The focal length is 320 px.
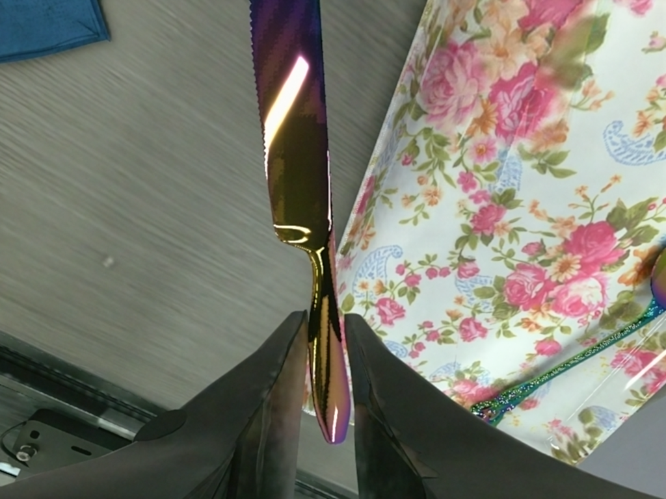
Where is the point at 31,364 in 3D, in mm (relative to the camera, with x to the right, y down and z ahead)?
(-234, 90, 249)

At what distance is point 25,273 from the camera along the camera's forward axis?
198 millimetres

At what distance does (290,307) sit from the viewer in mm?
202

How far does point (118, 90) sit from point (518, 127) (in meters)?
0.19

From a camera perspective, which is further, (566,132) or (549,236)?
(549,236)

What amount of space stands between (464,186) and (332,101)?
0.254 ft

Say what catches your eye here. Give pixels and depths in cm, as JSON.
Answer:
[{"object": "iridescent spoon", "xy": [503, 397], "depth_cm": 21.7}, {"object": "iridescent knife", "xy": [296, 216], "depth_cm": 9.9}]

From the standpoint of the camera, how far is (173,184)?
0.17m

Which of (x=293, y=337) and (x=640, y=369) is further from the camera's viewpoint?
(x=640, y=369)

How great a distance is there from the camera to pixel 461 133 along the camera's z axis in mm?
152

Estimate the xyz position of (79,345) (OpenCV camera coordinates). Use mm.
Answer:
(-175, 66, 221)

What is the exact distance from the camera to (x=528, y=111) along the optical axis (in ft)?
0.48

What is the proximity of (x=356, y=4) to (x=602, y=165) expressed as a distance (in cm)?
13.8

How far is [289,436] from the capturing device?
80 millimetres

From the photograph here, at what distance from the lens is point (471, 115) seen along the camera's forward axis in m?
0.15

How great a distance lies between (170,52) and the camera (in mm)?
145

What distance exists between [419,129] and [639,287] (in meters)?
0.16

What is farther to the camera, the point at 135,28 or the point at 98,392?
the point at 98,392
